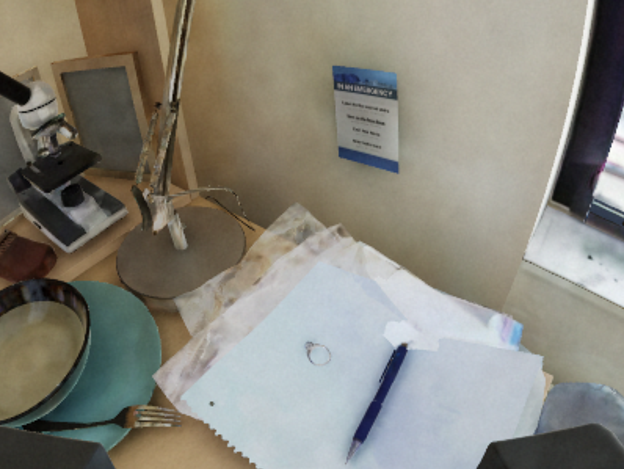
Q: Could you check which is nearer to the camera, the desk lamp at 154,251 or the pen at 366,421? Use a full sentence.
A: For the desk lamp at 154,251 versus the pen at 366,421, closer to the camera is the pen.
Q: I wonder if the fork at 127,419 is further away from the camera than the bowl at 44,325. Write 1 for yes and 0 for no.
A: 0
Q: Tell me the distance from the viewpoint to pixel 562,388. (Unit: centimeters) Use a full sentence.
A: The estimated depth of pixel 562,388 from the camera is 28.7 cm.
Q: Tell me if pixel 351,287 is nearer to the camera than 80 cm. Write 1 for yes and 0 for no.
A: 1
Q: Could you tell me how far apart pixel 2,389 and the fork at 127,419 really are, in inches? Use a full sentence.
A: A string stretched from pixel 2,389 to the fork at 127,419 would measure 6.6 in.
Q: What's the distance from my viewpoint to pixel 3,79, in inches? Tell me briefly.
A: The distance from the camera to pixel 3,79 is 15.0 in.
